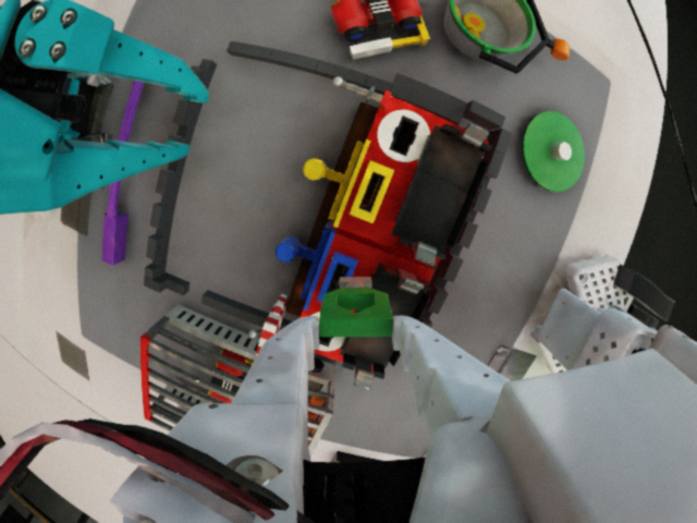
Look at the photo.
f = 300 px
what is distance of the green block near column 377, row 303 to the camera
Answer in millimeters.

Approx. 106 millimeters

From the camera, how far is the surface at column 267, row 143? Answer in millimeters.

Approx. 184 millimeters

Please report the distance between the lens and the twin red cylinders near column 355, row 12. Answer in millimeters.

Approx. 138 millimeters

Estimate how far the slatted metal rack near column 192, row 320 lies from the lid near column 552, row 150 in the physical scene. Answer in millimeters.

Approx. 285 millimeters

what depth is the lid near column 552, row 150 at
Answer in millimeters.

Approx. 166 millimeters

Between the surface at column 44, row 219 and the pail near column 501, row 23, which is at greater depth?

The surface at column 44, row 219

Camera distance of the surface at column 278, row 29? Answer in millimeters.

Approx. 160 millimeters

